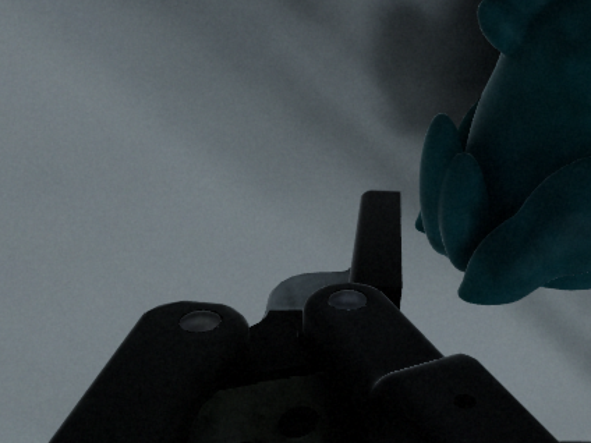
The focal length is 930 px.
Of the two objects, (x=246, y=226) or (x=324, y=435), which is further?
(x=246, y=226)

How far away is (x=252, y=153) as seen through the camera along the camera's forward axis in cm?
24.2

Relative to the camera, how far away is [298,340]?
4.80 inches

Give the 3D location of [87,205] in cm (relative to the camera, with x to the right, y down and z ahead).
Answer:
(-5.7, -0.4, 26.5)

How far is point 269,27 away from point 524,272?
8.0cm

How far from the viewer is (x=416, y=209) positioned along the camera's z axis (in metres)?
0.253

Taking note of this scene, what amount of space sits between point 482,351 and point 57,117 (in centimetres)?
15.6

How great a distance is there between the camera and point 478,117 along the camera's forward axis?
18.8cm

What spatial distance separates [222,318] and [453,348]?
0.203 m

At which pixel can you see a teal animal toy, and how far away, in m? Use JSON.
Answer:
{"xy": [588, 138], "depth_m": 0.169}

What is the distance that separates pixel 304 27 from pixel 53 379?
0.635 ft

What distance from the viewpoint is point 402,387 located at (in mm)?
95

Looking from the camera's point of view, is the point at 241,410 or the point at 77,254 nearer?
the point at 241,410

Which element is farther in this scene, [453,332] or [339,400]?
[453,332]

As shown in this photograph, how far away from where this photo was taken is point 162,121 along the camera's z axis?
0.236m

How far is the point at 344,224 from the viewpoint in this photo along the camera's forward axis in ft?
0.856

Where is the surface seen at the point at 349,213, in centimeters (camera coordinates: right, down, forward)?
(1.5, -0.2, 25.7)

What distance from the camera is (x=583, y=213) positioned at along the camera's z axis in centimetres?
16.6
